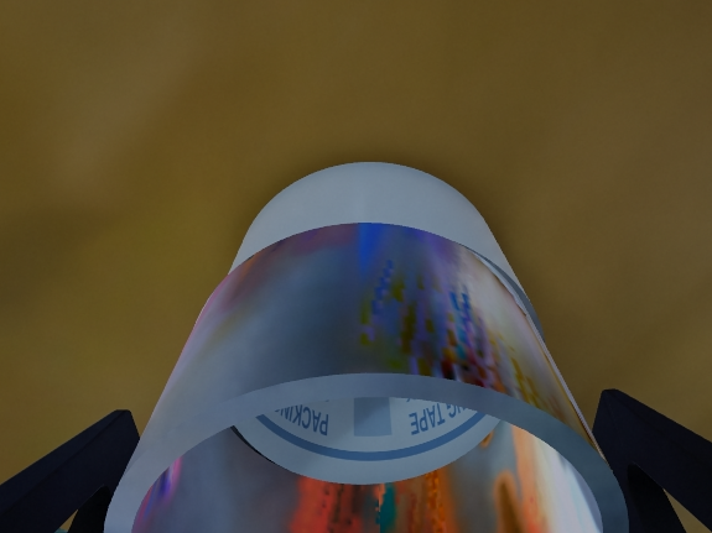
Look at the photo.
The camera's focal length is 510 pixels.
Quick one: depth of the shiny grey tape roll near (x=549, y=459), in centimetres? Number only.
10.5
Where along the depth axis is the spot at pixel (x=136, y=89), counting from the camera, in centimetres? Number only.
13.7
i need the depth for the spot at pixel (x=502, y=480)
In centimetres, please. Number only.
12.2
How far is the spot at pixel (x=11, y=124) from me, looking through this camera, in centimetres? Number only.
14.1
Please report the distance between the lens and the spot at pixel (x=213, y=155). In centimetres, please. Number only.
14.5
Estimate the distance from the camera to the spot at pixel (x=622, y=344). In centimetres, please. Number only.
17.7
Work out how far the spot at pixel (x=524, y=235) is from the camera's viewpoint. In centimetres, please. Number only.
15.7
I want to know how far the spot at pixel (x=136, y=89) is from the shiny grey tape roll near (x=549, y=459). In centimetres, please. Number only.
13.5
